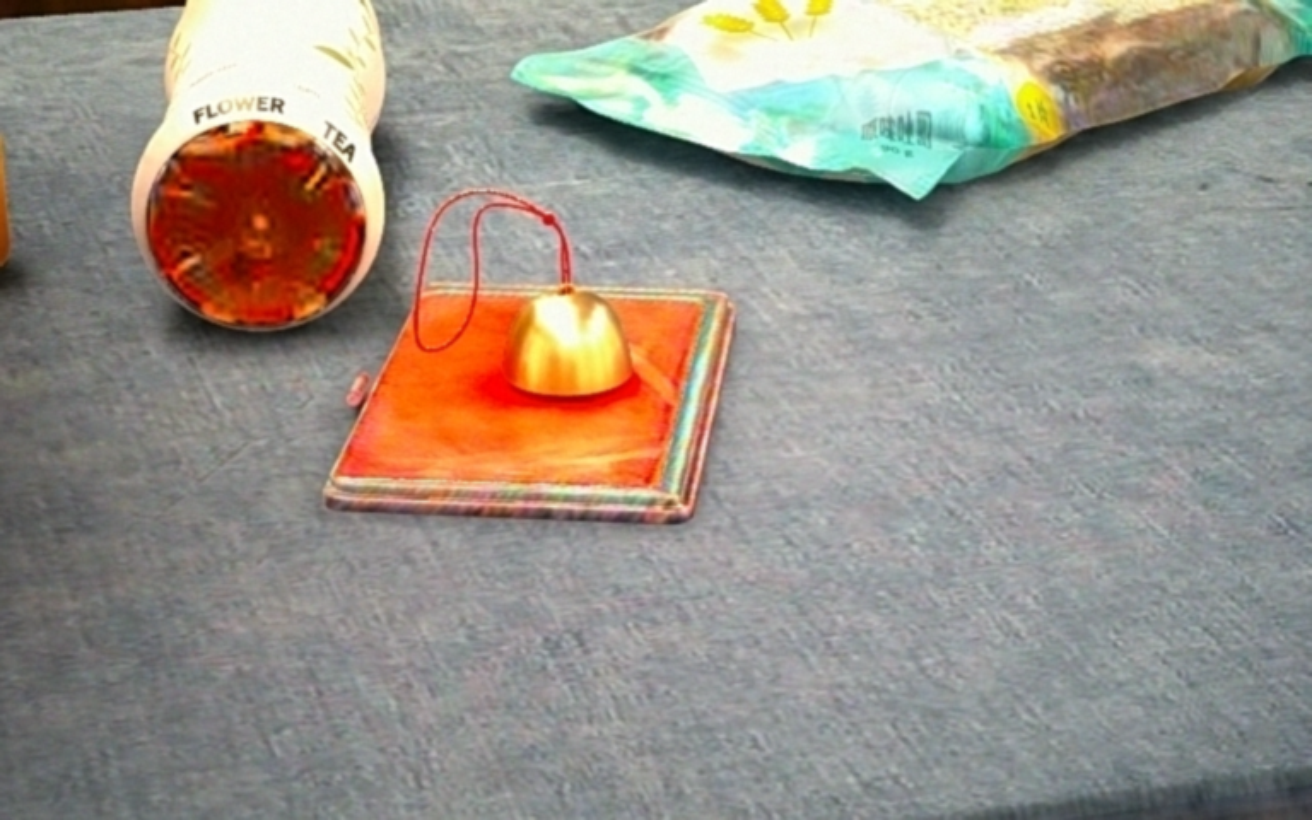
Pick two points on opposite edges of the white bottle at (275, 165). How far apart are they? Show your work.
Actual size ≈ 5.8 cm
Edge pixels: (138, 165), (375, 165)
Apparent size = 375 - 138 = 237 px
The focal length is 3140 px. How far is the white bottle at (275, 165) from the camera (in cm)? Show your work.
Depth = focal length · actual size / apparent size = 3140 · 5.8 / 237 = 76.8 cm
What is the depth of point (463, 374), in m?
0.748
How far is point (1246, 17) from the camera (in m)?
0.967
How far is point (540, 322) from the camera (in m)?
0.731
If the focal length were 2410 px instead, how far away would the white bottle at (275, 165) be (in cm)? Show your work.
Depth = focal length · actual size / apparent size = 2410 · 5.8 / 237 = 59.0 cm
